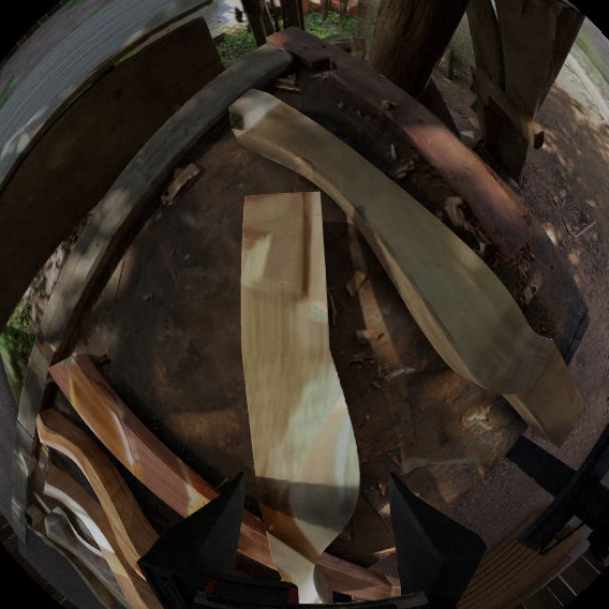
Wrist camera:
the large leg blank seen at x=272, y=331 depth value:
6.0 inches
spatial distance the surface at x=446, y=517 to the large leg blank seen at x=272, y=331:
5.2 inches
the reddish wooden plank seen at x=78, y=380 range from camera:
7.9 inches
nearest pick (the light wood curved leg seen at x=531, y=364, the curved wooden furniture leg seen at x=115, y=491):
the light wood curved leg
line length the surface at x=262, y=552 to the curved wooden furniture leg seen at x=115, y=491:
6.8 inches
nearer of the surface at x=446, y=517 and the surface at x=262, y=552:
the surface at x=446, y=517
